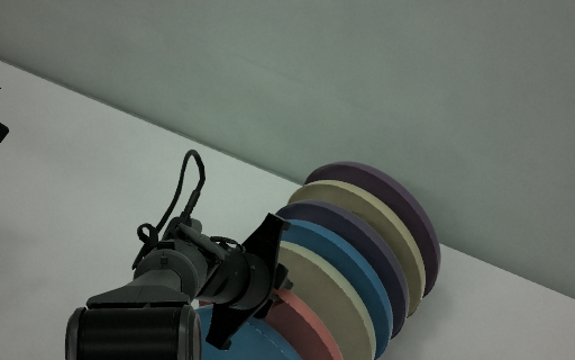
### does point (x=315, y=358) exceed 0.9 m in distance from the camera
Answer yes or no.
Yes

### Give me the depth of point (x=413, y=305). Reply in plain English.
Along the camera's viewing axis, point (x=413, y=305) is 1.75 m out.

### Range to point (x=61, y=228)? Reply in plain English.
Relative to the camera, point (x=61, y=228) sits at a depth of 1.95 m.

### Length of the straight line joining point (x=74, y=299) and point (x=315, y=358)? Reply in plain English.
From point (x=74, y=299) to point (x=315, y=358) it is 0.38 m.

### Tell me the distance from the viewpoint to point (x=565, y=151). Reply in plain English.
The distance between the camera and point (x=565, y=151) comes out to 1.65 m.

### distance from camera to point (x=74, y=299)? Reply in plain English.
From the lens, point (x=74, y=299) is about 1.86 m away.

